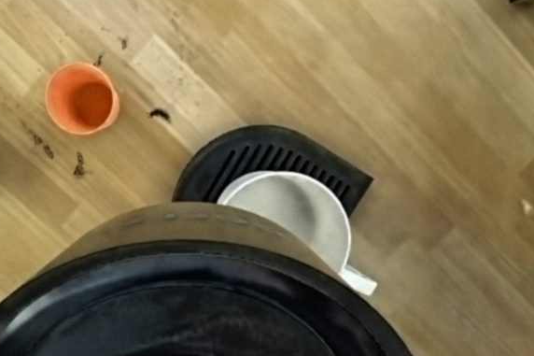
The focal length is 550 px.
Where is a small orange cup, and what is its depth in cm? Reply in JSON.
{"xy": [94, 97], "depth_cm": 36.8}
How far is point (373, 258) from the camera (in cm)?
39.8
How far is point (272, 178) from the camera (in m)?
0.340
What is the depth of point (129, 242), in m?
0.117
